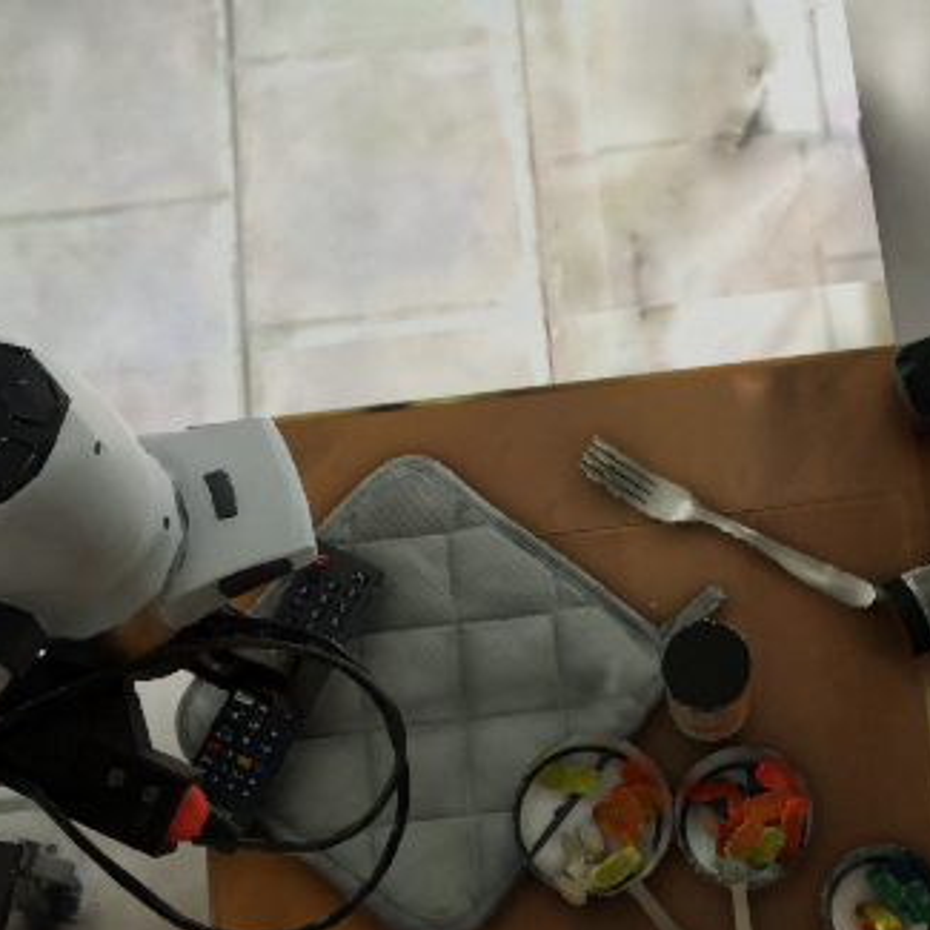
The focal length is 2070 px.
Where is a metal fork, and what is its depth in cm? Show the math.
Position in the image: (842, 585)
Endpoints: (584, 455), (865, 606)
Apparent size = √((865 − 584)² + (606 − 455)²) = 319 px
Actual size ≈ 17.5 cm
Distance from the camera = focal length × actual size ÷ apparent size = 2070 × 17.5 ÷ 319 = 113.6 cm
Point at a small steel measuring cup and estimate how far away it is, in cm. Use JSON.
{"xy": [842, 882], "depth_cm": 108.4}
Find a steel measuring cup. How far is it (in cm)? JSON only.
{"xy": [716, 765], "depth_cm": 109.8}
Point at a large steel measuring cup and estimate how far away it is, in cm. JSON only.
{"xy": [530, 805], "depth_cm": 109.1}
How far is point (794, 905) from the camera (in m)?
1.083
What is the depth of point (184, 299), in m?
2.142
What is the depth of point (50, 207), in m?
2.176
